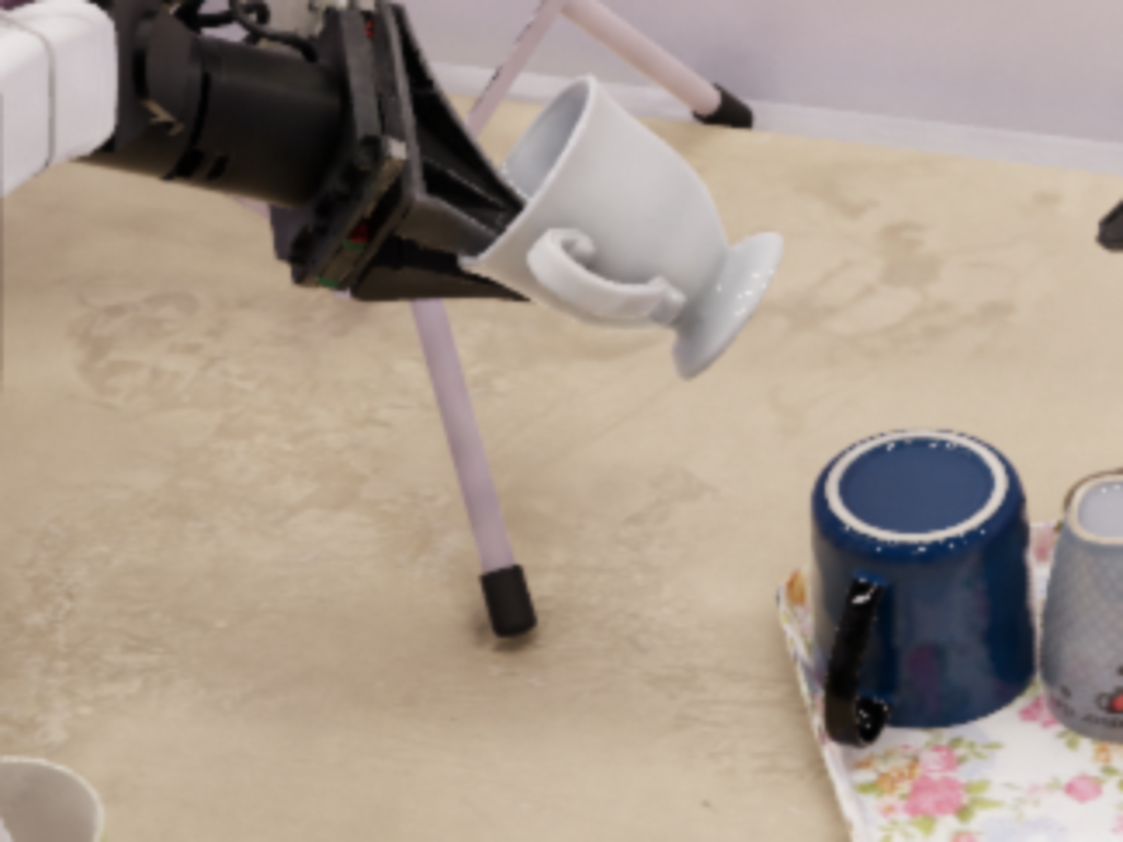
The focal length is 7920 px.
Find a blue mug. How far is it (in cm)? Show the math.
Location: (916, 608)
Edge pixels: (917, 430), (929, 730)
Size in pixels = √((929 - 917)² + (730 - 430)²) = 300 px
True size ≈ 11.7 cm
Depth = focal length · true size / size in pixels = 7920 · 11.7 / 300 = 308.9 cm
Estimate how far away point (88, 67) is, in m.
2.80
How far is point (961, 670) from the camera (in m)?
3.05
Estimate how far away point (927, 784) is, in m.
3.04
